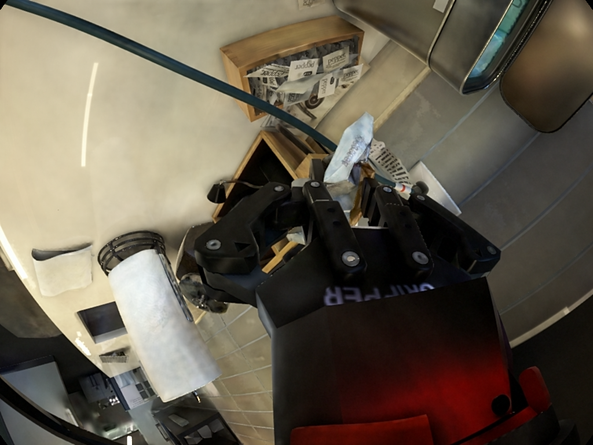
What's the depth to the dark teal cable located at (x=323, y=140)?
approximately 233 mm
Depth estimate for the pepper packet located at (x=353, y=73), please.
approximately 297 mm
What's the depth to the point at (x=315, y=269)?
approximately 83 mm
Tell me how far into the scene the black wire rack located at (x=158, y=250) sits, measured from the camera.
approximately 461 mm
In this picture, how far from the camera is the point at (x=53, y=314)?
approximately 441 mm
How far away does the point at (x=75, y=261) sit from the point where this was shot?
approximately 358 mm
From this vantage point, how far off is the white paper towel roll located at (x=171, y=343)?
approximately 367 mm
